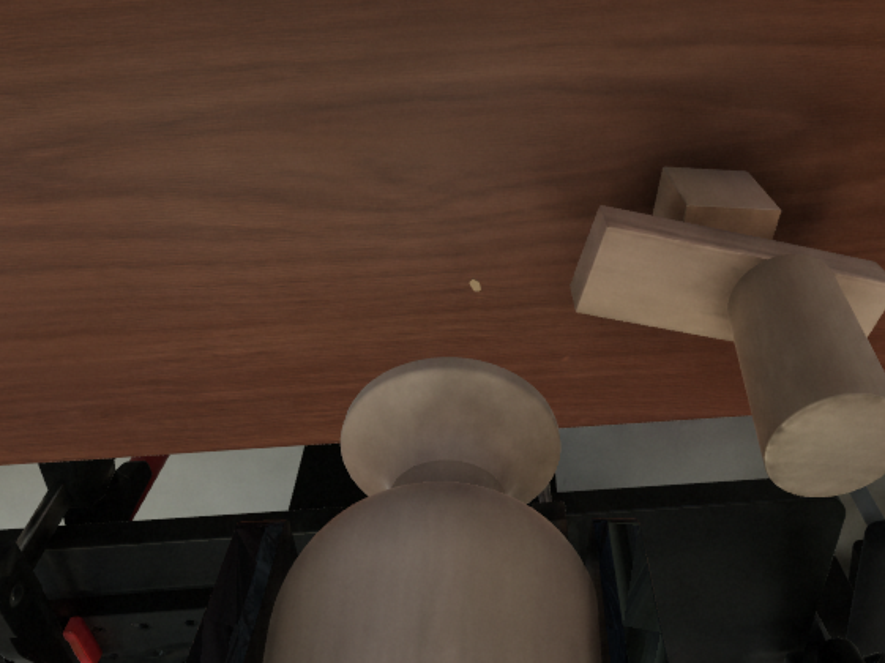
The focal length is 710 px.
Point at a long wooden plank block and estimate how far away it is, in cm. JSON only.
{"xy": [617, 270], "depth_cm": 19.8}
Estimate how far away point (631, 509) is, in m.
0.368
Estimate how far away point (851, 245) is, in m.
0.248
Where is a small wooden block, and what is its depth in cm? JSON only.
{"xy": [680, 187], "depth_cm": 21.5}
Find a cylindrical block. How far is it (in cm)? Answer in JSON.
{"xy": [816, 374], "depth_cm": 15.2}
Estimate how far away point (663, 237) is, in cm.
19.3
